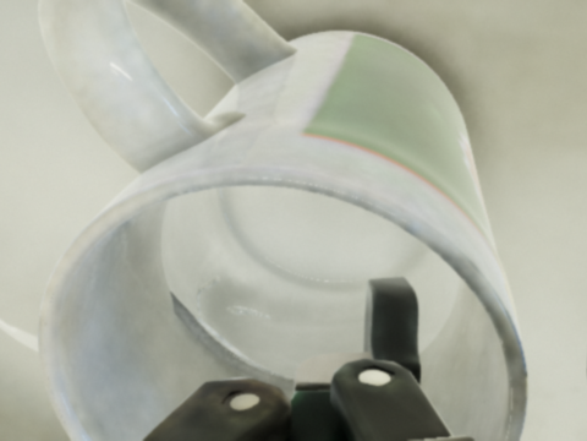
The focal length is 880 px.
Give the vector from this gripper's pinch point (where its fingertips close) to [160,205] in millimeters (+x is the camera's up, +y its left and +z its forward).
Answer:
(24, 69, 28)

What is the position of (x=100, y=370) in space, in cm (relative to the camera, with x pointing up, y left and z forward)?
(-3.2, 4.1, 18.9)

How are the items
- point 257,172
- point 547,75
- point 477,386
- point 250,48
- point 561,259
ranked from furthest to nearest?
1. point 561,259
2. point 547,75
3. point 250,48
4. point 477,386
5. point 257,172

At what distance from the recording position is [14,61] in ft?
0.831

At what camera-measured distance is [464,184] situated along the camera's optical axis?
17.9 centimetres

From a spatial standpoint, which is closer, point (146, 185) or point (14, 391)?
point (146, 185)

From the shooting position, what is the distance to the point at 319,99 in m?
0.179

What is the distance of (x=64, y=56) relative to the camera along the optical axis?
153mm

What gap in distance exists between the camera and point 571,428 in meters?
0.275

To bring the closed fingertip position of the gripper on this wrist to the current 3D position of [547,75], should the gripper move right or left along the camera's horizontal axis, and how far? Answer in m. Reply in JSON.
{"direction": "right", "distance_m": 0.029}

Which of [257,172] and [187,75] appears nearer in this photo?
[257,172]

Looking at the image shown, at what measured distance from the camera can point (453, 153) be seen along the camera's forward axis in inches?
7.43

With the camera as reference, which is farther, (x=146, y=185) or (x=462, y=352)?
(x=462, y=352)

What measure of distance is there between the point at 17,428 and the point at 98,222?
155mm

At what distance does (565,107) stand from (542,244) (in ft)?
0.138

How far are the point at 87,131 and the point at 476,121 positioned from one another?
114mm

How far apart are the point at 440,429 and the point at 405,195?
0.048 meters

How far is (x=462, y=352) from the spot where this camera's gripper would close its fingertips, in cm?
2.7

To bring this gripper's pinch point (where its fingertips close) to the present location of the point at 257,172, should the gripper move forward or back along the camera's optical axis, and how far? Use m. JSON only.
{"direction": "back", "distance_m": 0.027}

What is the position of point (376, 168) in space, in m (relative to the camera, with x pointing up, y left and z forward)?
(0.009, -0.014, 0.150)

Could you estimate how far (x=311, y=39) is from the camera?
0.228 meters

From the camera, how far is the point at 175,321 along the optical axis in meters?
0.215

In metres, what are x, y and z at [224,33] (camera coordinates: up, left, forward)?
(0.043, 0.016, 0.202)

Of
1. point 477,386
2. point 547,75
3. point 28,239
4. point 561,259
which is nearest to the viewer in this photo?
point 477,386

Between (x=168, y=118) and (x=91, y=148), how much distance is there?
11.5cm

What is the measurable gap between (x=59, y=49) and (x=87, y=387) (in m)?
0.072

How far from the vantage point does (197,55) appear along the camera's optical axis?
249 mm
